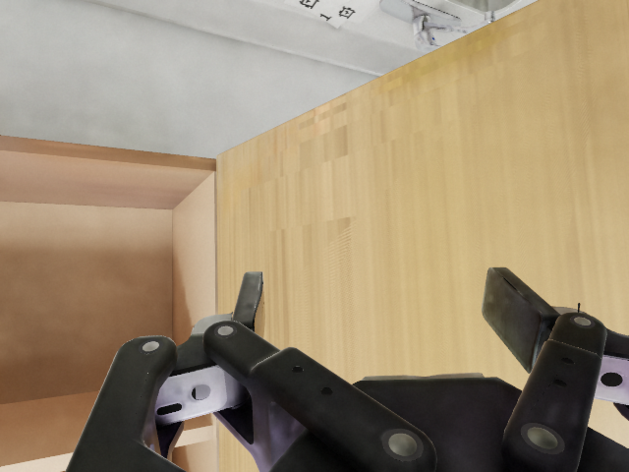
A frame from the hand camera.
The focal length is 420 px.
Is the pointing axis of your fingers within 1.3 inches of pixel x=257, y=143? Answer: nope
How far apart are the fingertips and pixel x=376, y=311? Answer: 7.3 inches in a straight line.
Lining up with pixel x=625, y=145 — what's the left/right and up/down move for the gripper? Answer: 6.0 inches to the right and 1.7 inches up to line up with pixel x=625, y=145.
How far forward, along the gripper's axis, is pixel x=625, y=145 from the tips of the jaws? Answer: Roughly 2.7 inches.
